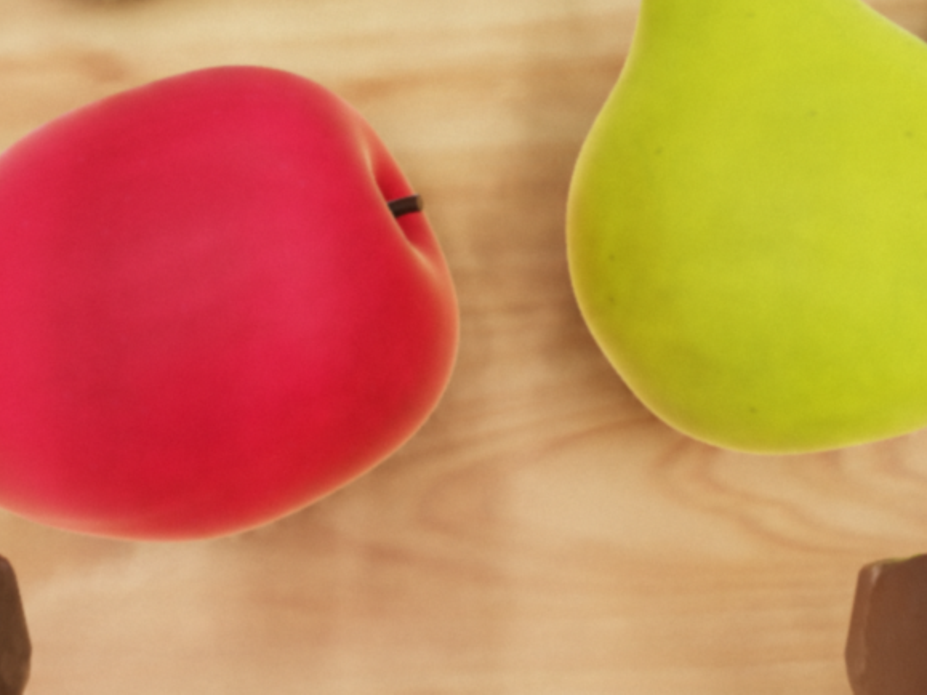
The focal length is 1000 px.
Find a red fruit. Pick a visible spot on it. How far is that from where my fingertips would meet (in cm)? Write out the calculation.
Where the fingertips would meet: at (438, 536), depth ≈ 8.4 cm
Red fruit: at (157, 324), depth ≈ 12.2 cm
Forward = object depth − fingertip depth = 12.2 − 8.4 = 3.8 cm
Right of the fingertips ≈ -3.8 cm
Down from the fingertips ≈ -1.4 cm
Distance = √(forward² + right² + down²) = √(3.8² + (-3.8)² + (-1.4)²) = 5.6 cm
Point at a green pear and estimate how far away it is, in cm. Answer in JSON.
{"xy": [762, 144], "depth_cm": 12.4}
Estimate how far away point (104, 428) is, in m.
0.124
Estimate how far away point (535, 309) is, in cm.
18.8
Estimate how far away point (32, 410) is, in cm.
12.4
